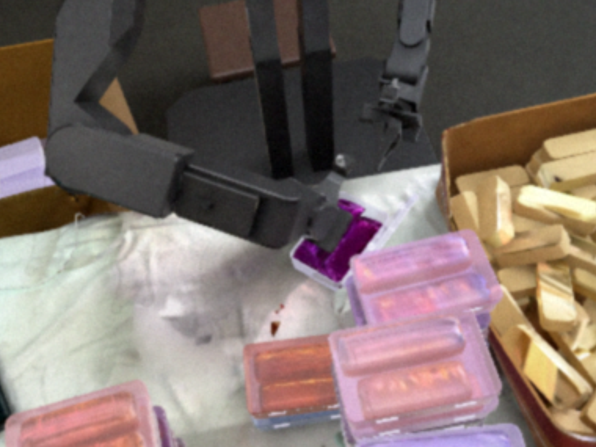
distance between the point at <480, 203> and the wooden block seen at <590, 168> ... 0.17 meters
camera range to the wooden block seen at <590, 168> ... 0.98 meters
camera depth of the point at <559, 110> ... 1.00 meters
